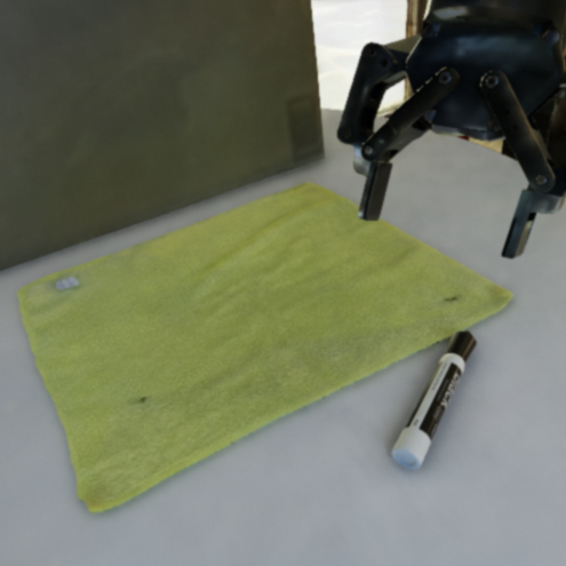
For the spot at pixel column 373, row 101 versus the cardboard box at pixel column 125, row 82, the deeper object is the cardboard box at pixel column 125, row 82.
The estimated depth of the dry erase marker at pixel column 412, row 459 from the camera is 12 in.
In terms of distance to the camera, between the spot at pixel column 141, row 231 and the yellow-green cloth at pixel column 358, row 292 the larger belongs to the spot at pixel column 141, row 231.
